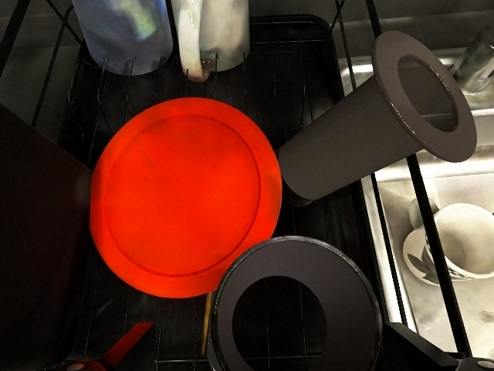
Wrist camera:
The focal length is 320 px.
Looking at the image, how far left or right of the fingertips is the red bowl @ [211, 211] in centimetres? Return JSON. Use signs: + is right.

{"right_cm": -3.5}

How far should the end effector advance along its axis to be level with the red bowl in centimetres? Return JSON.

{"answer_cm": 10.3}

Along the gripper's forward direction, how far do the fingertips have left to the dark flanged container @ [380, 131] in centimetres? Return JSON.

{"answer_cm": 3.4}

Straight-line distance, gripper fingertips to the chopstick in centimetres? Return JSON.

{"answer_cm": 13.0}

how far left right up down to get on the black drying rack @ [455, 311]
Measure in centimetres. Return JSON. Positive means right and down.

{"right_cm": 9.9, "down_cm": -0.1}

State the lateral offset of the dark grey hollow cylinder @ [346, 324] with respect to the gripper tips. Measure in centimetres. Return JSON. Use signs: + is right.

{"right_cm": 4.3}

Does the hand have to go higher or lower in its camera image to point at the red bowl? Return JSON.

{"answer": "up"}

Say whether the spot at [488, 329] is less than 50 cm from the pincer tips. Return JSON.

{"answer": true}

